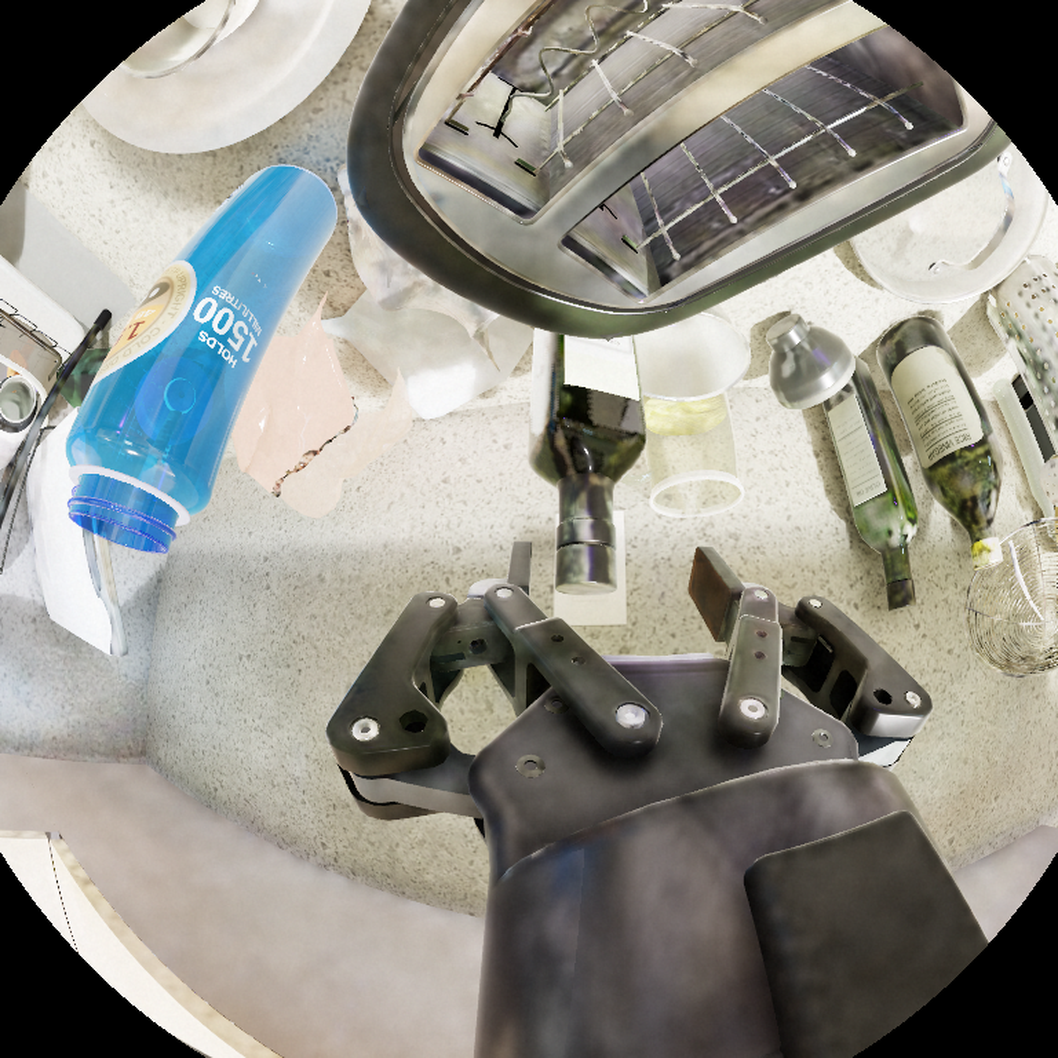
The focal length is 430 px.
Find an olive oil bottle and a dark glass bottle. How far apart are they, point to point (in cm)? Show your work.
Olive oil bottle: pixel (566, 449), depth ≈ 20.4 cm
Dark glass bottle: pixel (949, 467), depth ≈ 24.2 cm
Gap across the image ≈ 35.1 cm
Depth gap = 24.2 − 20.4 = 3.8 cm
Straight-line distance = √(gap across the image² + depth gap²) = √(35.1² + 3.8²) = 35.3 cm
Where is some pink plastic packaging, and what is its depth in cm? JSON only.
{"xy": [280, 412], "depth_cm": 35.9}
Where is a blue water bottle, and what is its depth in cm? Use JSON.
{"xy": [190, 323], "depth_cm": 14.5}
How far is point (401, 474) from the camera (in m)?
0.509
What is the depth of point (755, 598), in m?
0.116
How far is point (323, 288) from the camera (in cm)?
32.4
